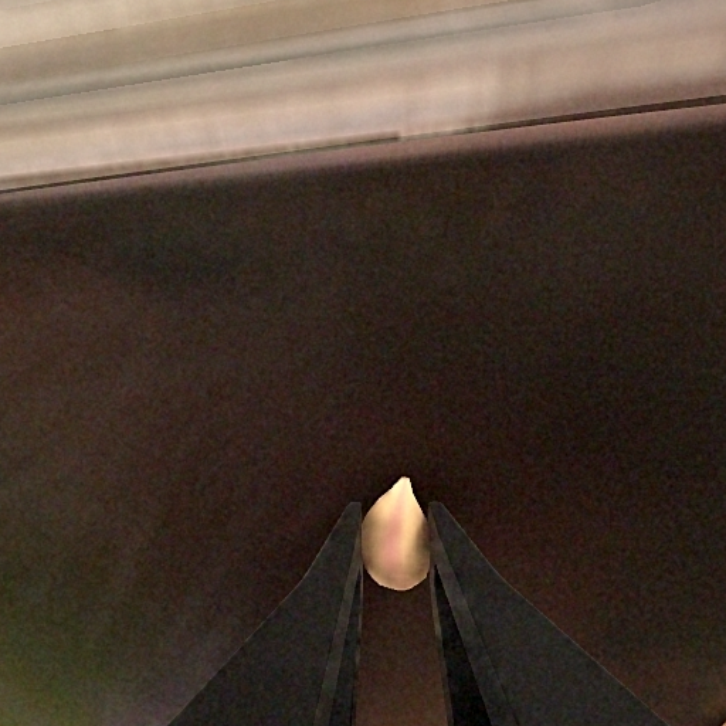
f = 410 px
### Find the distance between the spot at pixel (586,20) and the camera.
7.3 centimeters from the camera.

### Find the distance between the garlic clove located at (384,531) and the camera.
9.1 centimeters from the camera.

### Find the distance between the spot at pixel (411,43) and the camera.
7.6 centimeters from the camera.

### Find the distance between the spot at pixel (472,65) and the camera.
7.5 centimeters from the camera.

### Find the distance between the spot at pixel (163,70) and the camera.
8.4 centimeters from the camera.

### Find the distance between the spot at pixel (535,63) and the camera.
7.4 centimeters from the camera.

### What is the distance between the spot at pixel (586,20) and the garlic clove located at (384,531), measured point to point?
Just about 9.9 centimeters.

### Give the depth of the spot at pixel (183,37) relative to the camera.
Roughly 9.0 centimeters.

